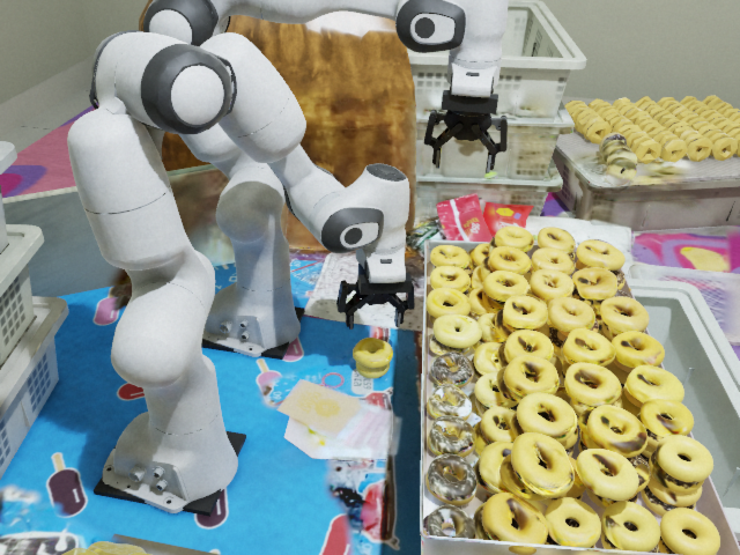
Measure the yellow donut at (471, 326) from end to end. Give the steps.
Real size ≈ 8.2 cm
Edges: (433, 331), (482, 331)
Size in pixels = 482 - 433 = 49 px
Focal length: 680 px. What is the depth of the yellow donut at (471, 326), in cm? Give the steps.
Depth = focal length · real size / size in pixels = 680 · 8.2 / 49 = 113.8 cm
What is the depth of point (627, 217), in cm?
185.2
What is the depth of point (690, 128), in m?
1.904
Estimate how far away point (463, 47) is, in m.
1.096
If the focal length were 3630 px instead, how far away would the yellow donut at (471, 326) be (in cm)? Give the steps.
Depth = focal length · real size / size in pixels = 3630 · 8.2 / 49 = 607.5 cm
